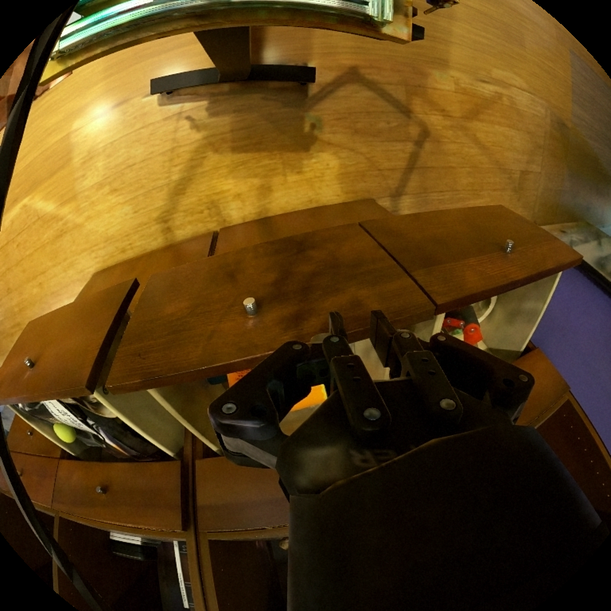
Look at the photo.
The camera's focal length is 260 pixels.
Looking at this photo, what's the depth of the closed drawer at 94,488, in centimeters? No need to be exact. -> I'd estimate 29 cm.
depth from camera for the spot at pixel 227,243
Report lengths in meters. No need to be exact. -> 0.94 m.
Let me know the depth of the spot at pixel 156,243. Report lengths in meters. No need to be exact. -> The depth is 1.05 m.
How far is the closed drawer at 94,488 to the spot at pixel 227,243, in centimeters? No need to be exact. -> It's about 88 cm.
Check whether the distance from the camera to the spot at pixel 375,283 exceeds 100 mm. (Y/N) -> Y
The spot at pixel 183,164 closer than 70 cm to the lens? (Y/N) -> N
